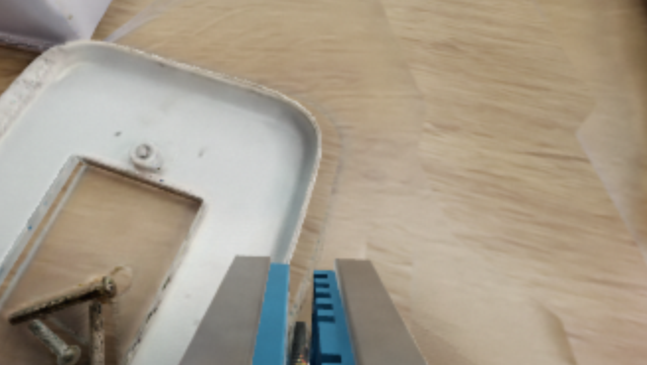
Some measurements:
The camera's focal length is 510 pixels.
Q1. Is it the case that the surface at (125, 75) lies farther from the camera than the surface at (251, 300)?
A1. Yes.

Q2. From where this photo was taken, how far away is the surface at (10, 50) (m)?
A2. 0.154

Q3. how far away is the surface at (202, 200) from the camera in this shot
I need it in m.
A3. 0.132

